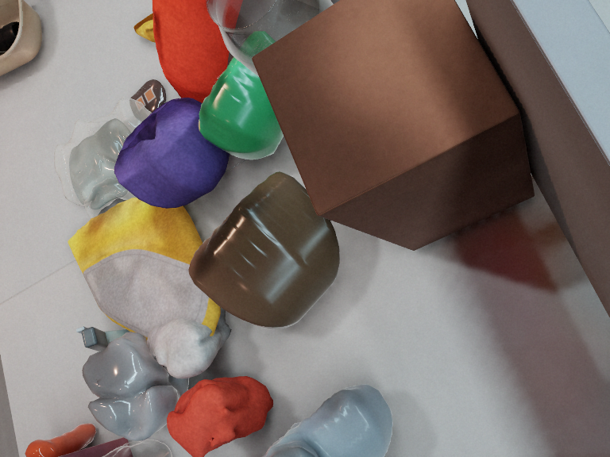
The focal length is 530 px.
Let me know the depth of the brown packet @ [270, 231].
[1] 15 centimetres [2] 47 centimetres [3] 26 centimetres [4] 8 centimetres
2

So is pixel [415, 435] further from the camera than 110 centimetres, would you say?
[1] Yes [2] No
2

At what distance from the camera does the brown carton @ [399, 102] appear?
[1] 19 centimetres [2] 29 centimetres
2

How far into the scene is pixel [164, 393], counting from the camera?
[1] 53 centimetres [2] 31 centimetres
1

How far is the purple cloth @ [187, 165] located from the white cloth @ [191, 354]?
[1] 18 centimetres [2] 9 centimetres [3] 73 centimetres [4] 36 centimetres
1

